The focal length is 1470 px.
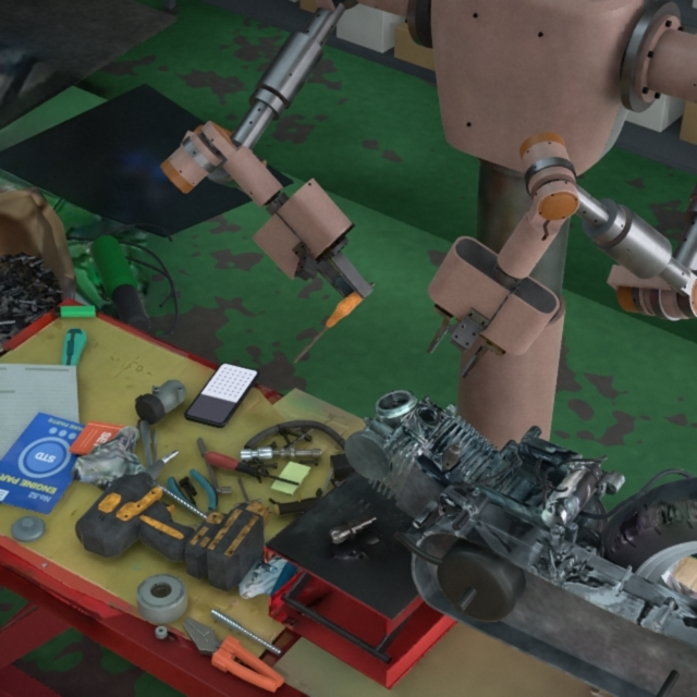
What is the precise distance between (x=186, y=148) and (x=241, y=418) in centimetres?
65.4

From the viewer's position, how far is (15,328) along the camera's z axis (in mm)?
3710

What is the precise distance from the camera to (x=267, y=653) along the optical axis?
212.9 cm

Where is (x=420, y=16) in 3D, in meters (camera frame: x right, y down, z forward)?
(0.113, -0.519, 2.302)

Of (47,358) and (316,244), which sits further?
(47,358)

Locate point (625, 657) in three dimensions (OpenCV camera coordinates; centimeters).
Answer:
(34.6, 38.5, 183.3)

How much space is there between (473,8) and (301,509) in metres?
0.82

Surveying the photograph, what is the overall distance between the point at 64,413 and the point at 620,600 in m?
1.13

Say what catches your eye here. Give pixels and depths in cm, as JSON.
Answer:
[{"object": "clear plastic bag", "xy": [117, 456], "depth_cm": 240.9}, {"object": "black smartphone", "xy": [237, 383], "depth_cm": 261.0}, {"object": "grey engine", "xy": [596, 624], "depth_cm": 183.2}, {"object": "orange pliers", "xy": [202, 633], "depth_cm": 214.1}, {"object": "cordless drill", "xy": [214, 551], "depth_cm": 218.5}]

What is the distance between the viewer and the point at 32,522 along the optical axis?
2.31 meters

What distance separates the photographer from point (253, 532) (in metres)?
2.22

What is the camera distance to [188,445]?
8.166ft

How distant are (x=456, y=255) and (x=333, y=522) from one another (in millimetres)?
536

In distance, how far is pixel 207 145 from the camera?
6.712 feet

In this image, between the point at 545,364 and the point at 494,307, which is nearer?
the point at 494,307

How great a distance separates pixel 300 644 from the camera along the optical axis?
2133 millimetres

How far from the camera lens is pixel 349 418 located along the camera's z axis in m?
2.55

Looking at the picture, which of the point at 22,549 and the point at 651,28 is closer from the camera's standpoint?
the point at 651,28
